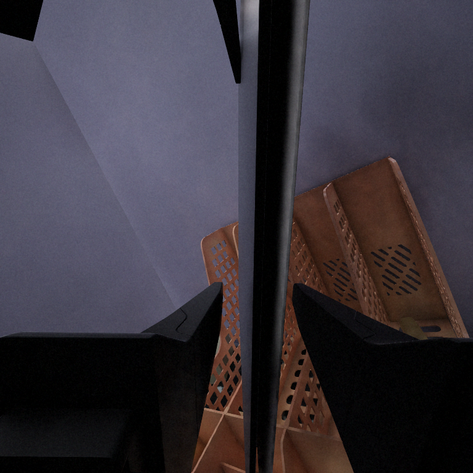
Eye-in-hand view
From the tips of the fingers, how far forward along the approach axis is the spot at <319, 402>?
(A) 115 mm
(B) 58 mm
(C) 29 mm
A
Is the target, the spot at <319, 402>, left or right of where the fingers are?
(A) left
(B) right
B
Check the wrist cam and decide if the hand goes up or down to aim at the spot at <319, 402>.
(A) down
(B) up
A
Is the spot at <406, 273> leftward or rightward of the gripper?
(A) left
(B) right
B
